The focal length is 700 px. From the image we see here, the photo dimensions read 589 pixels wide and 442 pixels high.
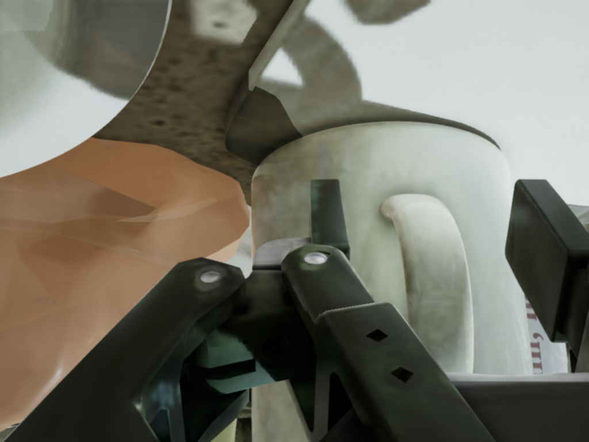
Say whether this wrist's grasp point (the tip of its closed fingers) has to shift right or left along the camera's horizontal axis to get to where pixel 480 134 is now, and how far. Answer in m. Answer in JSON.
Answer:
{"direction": "right", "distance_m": 0.030}

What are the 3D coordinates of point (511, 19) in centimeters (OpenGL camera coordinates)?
(5.3, 5.0, -17.3)

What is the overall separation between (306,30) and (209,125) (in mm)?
76

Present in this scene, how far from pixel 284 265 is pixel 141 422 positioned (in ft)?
0.143

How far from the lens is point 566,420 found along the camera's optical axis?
0.301 ft

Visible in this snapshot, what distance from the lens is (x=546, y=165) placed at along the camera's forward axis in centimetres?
26.0

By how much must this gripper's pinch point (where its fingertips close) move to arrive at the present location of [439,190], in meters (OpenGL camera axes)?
(0.012, 0.007, -0.042)

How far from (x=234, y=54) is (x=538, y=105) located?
9.4 cm

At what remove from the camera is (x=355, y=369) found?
3.58 inches

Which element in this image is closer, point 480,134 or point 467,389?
point 467,389

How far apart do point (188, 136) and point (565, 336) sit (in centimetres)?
15.4

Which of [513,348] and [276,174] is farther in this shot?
[276,174]

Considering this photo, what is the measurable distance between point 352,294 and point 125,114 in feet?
0.479

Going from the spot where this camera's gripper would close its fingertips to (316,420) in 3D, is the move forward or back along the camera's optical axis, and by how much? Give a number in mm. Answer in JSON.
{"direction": "back", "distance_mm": 59}

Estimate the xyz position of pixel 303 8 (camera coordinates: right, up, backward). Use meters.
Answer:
(0.002, 0.051, -0.169)

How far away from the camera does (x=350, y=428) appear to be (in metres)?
0.091

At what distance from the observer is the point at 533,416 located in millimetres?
93

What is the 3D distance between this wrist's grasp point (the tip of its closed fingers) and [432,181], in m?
0.045

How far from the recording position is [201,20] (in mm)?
186

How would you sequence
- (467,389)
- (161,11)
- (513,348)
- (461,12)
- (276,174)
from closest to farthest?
(467,389) < (161,11) < (461,12) < (513,348) < (276,174)

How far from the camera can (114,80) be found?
0.457 ft

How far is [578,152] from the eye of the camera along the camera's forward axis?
0.249 m

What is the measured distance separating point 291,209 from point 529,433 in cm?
14.1

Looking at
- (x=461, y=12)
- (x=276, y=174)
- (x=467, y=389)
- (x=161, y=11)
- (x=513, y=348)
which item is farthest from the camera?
(x=276, y=174)

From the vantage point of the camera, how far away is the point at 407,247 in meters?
0.172

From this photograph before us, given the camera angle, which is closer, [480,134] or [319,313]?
[319,313]

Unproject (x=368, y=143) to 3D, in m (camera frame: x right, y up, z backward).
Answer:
(0.023, 0.024, -0.218)
